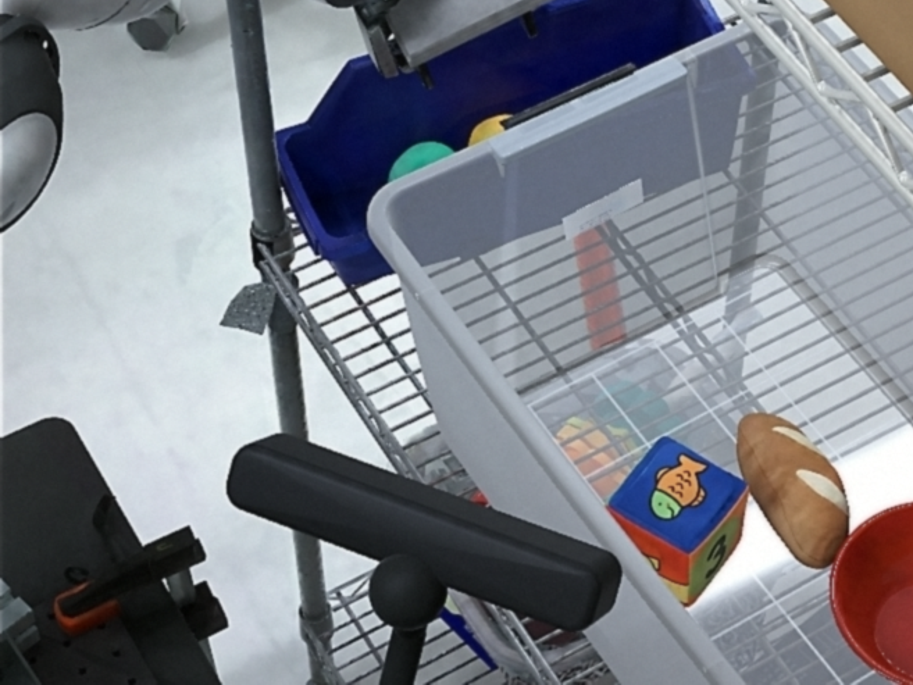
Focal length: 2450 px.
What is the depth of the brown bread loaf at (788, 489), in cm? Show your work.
Physical size ≈ 6.2 cm
Opposite edges: (760, 509), (829, 463)
Apparent size = √((829 − 760)² + (509 − 463)²) = 83 px
Depth = focal length × physical size / apparent size = 2450 × 6.2 / 83 = 183.0 cm
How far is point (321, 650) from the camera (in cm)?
240.5
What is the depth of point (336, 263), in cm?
194.1
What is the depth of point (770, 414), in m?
1.857
